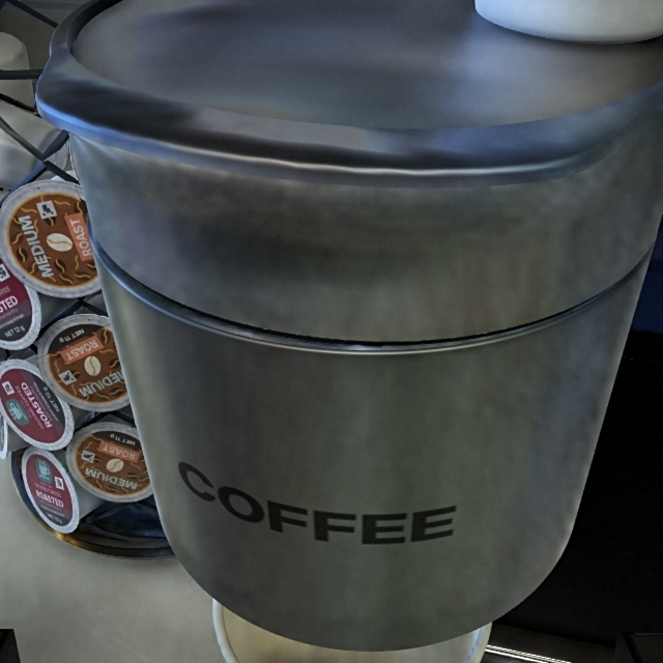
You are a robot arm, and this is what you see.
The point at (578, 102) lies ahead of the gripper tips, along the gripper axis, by 0.018 meters.
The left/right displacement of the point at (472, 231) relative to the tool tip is 0.021 meters right.
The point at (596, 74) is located 0.096 meters from the end effector's fingertips.
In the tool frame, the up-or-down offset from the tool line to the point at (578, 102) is 0.079 meters up.
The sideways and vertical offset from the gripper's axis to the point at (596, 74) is 0.042 meters right and 0.082 meters up.
